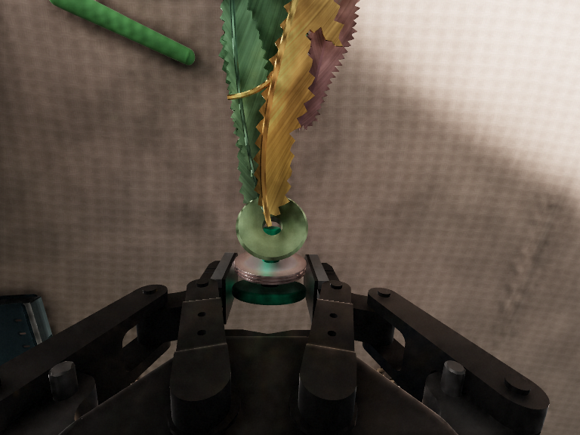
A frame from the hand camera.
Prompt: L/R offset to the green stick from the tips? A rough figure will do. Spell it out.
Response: ten centimetres to the left

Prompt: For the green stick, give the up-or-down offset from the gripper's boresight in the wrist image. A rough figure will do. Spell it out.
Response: fifteen centimetres up

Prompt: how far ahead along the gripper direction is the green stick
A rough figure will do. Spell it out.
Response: six centimetres

